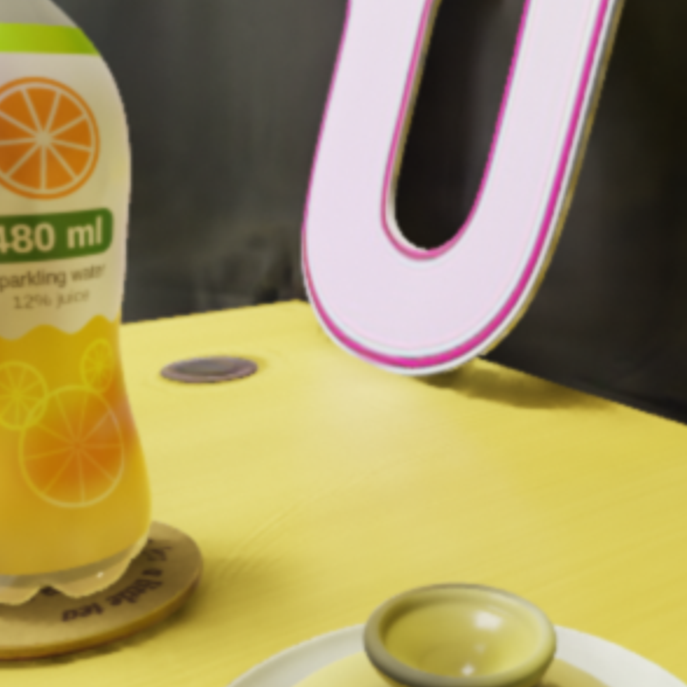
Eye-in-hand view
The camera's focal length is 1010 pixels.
Prompt: How far off is the point at x=290, y=89 from the water bottle @ x=19, y=260?
Response: 515 millimeters.

Prompt: Estimate depth: the water bottle @ x=19, y=260.
Response: 293 millimeters.

Prompt: Is the distance from the camera to the point at x=24, y=456 greater than the distance to the point at x=349, y=454? Write 1 for yes and 0 for no.
Response: 0

Prompt: What distance separates the point at x=108, y=223 from the camera?
Response: 309 millimeters.

Prompt: What's the range from the camera to the point at x=120, y=466?
Response: 324 millimeters.

Prompt: Find the distance between the point at x=622, y=132 and the camera.
Response: 572 millimeters.

Prompt: Is the point at x=290, y=89 or is the point at x=435, y=396 the farther one from the camera?
Response: The point at x=290, y=89.

Prompt: what's the real distance the point at x=120, y=466 to the point at x=108, y=223
Response: 75 millimeters.

